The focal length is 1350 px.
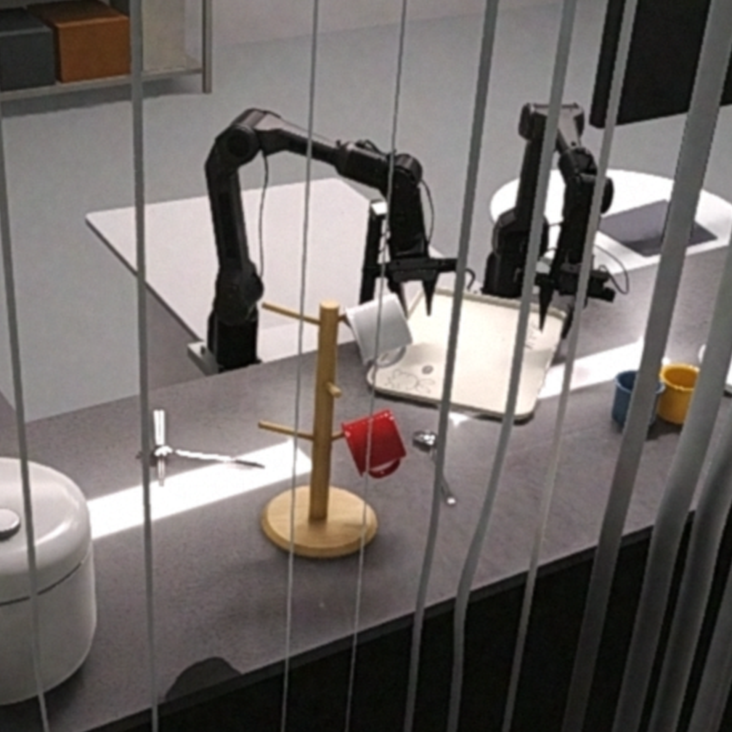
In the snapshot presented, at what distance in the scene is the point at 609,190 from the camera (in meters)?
2.096

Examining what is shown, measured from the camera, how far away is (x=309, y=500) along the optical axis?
5.914 ft

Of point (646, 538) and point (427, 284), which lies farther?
point (427, 284)

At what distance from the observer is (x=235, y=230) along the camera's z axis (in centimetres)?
218.0

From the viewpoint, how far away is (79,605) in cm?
142.6

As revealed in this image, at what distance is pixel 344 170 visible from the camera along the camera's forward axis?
2.077 metres

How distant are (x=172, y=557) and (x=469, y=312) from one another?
0.831 meters

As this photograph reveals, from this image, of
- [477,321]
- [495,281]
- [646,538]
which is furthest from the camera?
[495,281]

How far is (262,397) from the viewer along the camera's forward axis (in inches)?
80.51

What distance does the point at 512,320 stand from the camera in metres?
2.311

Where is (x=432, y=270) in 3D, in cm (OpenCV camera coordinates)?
(10.1, -14.5, 205.8)

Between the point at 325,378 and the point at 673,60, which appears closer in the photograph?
the point at 325,378

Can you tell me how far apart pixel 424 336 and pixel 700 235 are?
1031 mm

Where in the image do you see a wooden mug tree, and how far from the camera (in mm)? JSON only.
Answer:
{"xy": [321, 509], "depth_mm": 1756}

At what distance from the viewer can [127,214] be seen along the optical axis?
2.779 m

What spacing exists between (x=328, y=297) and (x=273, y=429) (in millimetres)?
897

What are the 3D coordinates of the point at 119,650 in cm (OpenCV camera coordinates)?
(-28.5, 33.0, 154.0)

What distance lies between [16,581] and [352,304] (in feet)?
4.232
